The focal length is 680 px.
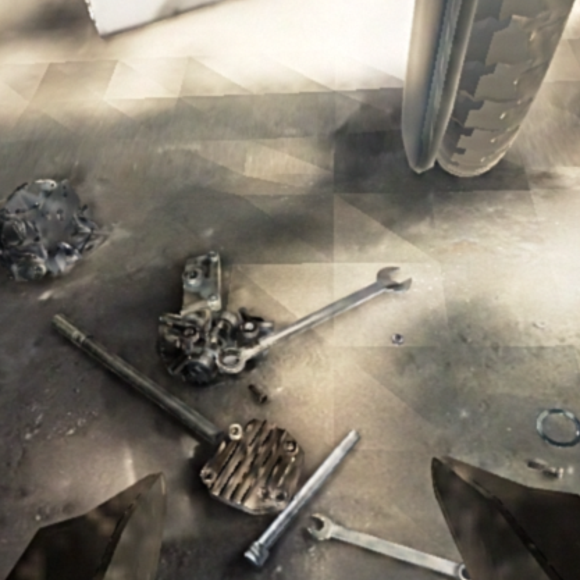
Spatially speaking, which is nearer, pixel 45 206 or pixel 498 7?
pixel 498 7

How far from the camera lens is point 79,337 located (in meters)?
0.721

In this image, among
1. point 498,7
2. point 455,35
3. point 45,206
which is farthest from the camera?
point 45,206

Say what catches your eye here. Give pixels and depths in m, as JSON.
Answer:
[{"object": "motorcycle", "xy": [476, 61], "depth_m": 0.506}, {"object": "finned cover", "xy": [253, 466], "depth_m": 0.609}]

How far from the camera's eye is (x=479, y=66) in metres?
0.505

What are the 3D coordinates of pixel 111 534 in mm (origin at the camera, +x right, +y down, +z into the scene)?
(-24, 33, 90)

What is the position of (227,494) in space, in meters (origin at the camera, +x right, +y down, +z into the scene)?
(-0.056, 0.182, 0.594)

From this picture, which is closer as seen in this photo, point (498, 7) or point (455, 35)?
point (455, 35)

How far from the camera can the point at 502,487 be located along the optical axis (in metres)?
0.102

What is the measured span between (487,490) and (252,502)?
1.690 ft

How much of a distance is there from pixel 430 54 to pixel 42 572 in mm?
350

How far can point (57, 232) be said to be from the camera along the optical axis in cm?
80.8

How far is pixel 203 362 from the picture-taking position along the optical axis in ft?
2.168

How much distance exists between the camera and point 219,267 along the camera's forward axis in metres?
0.784

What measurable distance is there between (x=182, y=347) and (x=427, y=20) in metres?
0.428

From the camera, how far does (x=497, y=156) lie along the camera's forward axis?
60.4cm

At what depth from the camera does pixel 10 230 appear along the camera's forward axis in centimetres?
79.6

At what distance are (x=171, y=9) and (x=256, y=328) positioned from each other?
0.759 metres
